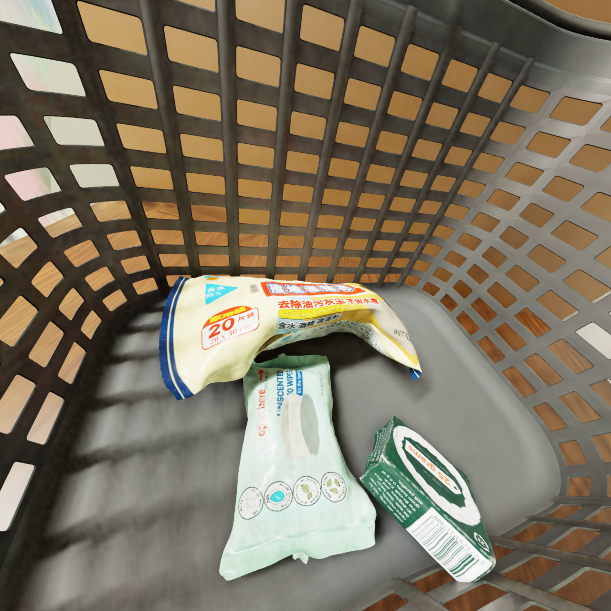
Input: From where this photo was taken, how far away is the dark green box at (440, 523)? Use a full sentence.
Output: From where the picture was taken, the dark green box at (440, 523) is about 4.4 inches away.
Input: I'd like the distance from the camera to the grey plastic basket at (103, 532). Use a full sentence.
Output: The grey plastic basket at (103, 532) sits 4.8 inches from the camera.
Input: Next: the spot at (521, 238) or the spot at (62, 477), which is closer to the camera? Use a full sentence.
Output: Depth-wise, of the spot at (521, 238) and the spot at (62, 477), the nearer is the spot at (62, 477).
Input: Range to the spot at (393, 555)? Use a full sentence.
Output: The camera is separated from the spot at (393, 555) by 5.3 inches.
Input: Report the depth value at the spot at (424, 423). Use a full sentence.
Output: In camera coordinates, the spot at (424, 423) has a depth of 7.8 inches.
